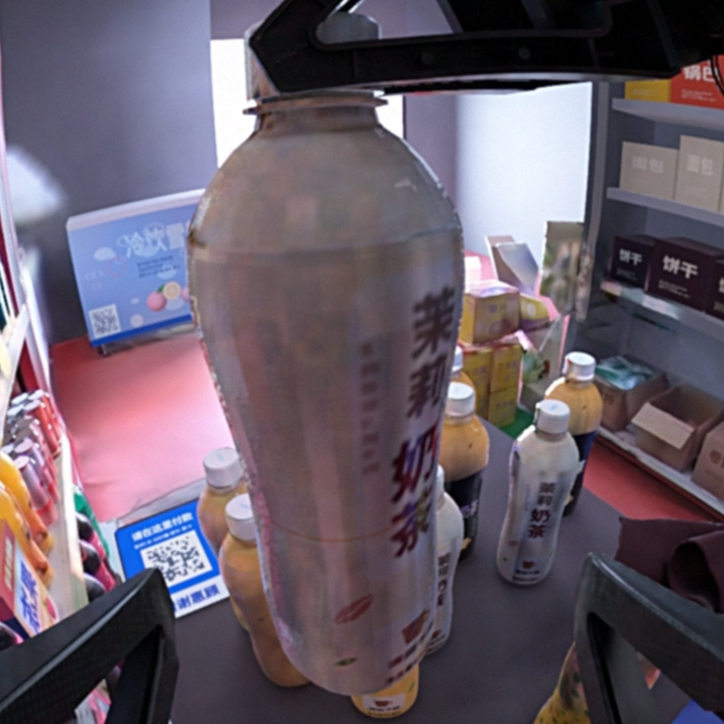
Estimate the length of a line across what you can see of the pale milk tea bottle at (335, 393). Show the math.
True span ≈ 5.5 cm
Opposite edges: (219, 400), (449, 387)
Span in pixels = √((449 − 219)² + (400 − 387)²) = 230 px
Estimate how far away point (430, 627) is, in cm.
18.0
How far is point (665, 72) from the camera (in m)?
0.072
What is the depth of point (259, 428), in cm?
11.3
